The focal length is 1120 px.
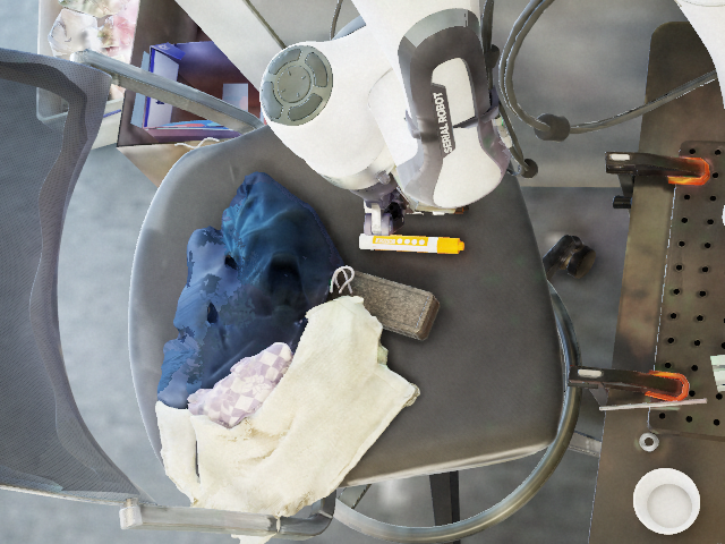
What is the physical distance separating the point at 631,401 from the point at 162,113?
4.185 ft

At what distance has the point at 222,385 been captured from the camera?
46.26 inches

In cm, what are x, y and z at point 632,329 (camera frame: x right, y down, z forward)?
(27.4, 5.8, 114.1)

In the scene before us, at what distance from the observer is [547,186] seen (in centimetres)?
206.8

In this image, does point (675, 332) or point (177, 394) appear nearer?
point (675, 332)

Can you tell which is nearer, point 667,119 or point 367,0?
point 367,0

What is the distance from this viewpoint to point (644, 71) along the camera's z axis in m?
1.587

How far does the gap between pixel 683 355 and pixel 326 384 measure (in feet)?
1.194

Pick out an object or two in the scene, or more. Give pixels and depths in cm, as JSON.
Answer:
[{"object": "white cup", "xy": [664, 513], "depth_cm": 107.3}, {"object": "purple checkered cloth", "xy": [266, 374], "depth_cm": 117.9}, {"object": "cream cloth", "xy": [301, 414], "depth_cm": 117.7}, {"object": "orange marker", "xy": [366, 240], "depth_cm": 129.8}]

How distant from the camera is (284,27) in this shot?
161.2 cm

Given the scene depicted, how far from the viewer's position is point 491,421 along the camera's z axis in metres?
1.192

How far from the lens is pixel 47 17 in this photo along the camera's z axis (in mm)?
2400

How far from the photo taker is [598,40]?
1.518m

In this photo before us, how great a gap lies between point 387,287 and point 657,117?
1.132 ft

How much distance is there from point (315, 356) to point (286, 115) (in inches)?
13.32

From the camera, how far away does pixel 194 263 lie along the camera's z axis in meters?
1.293

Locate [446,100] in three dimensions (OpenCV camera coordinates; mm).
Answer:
(62, -125, 820)

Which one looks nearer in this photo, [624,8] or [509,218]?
[509,218]
